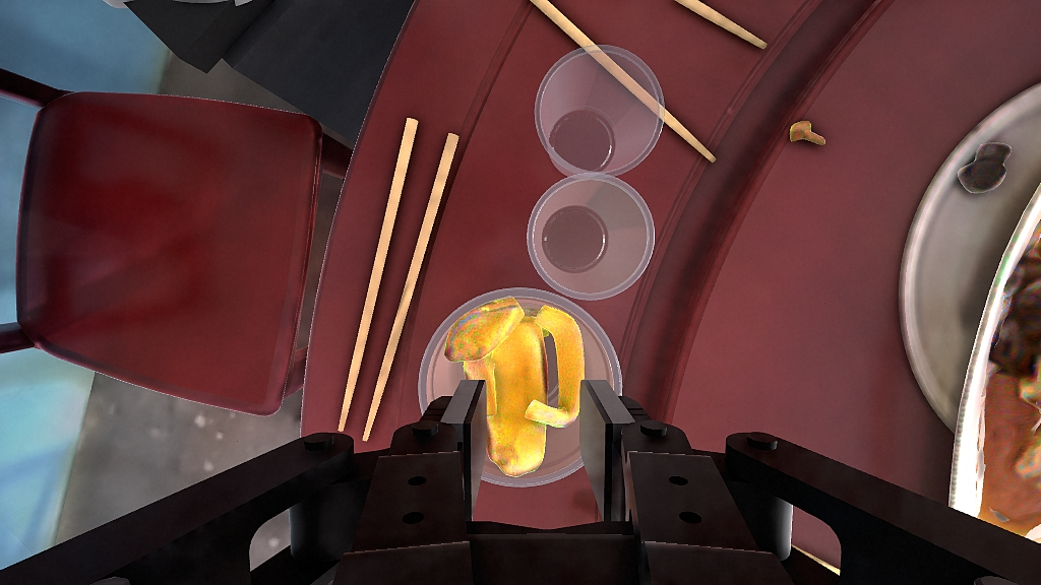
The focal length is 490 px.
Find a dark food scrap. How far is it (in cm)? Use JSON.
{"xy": [990, 169], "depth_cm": 29.7}
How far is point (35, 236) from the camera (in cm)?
68.6
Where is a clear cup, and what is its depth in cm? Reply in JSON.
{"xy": [596, 256], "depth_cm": 34.4}
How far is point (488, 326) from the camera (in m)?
0.28
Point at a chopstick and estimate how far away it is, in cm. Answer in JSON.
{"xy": [352, 383], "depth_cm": 35.1}
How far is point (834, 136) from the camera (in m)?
0.30
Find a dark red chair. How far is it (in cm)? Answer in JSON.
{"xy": [150, 208], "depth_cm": 68.1}
